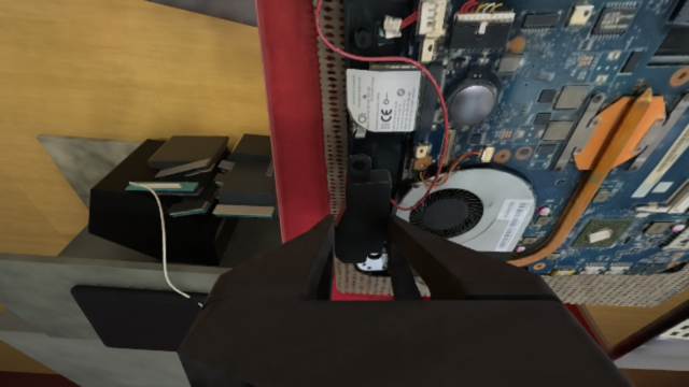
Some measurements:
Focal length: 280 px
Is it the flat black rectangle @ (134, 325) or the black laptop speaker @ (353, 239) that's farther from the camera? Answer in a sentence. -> Of the flat black rectangle @ (134, 325) and the black laptop speaker @ (353, 239), the one sitting further away is the flat black rectangle.
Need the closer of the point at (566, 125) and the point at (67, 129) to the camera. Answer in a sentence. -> In the depth comparison of the point at (566, 125) and the point at (67, 129), the closer one is the point at (566, 125).
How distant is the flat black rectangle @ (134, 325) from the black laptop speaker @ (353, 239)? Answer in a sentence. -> The distance separating the black laptop speaker @ (353, 239) and the flat black rectangle @ (134, 325) is roughly 99cm.
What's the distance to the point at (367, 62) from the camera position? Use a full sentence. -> The distance from the camera to the point at (367, 62) comes out to 13cm.
